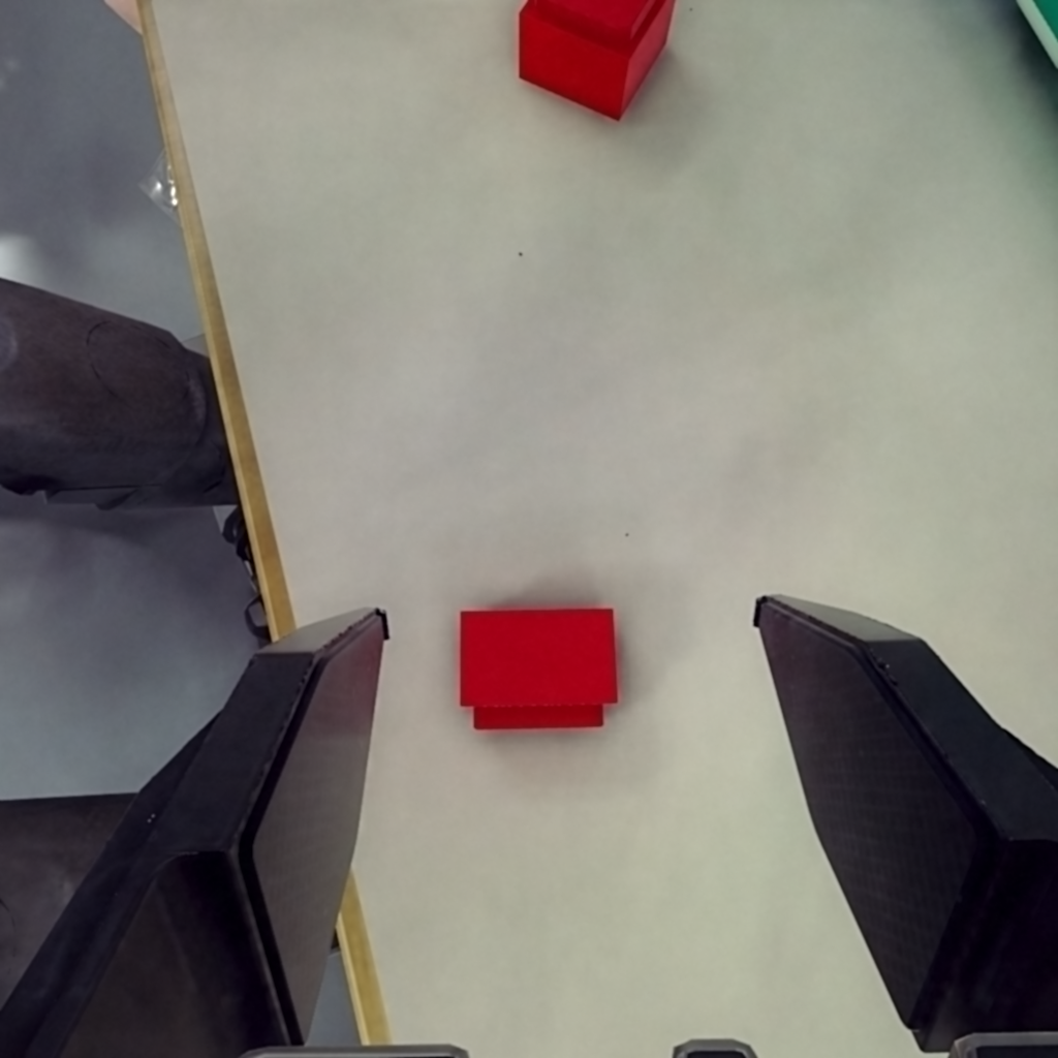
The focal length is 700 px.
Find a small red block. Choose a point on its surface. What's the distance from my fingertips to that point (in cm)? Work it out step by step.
Where the fingertips would meet: pixel (563, 633), depth ≈ 10.5 cm
Small red block: pixel (568, 671), depth ≈ 13.6 cm
Forward = object depth - fingertip depth = 13.6 - 10.5 = 3.1 cm
Right of the fingertips ≈ 0.3 cm
Down from the fingertips ≈ 1.2 cm
Straight-line distance = √(forward² + right² + down²) = √(3.1² + 0.3² + 1.2²) = 3.3 cm
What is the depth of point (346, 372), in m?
0.169
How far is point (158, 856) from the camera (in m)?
0.050
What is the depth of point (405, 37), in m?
0.195
